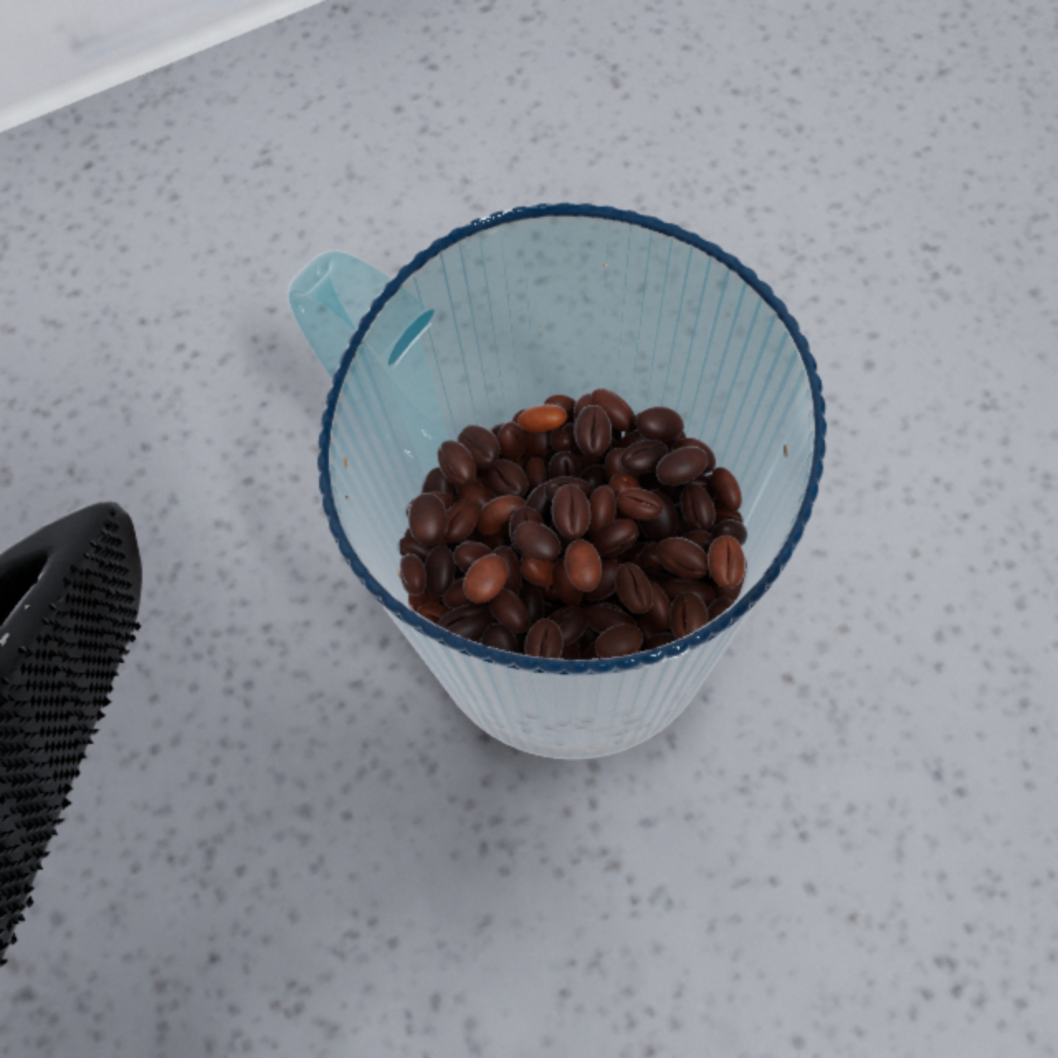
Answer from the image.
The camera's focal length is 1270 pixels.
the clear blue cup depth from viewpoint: 9.4 inches
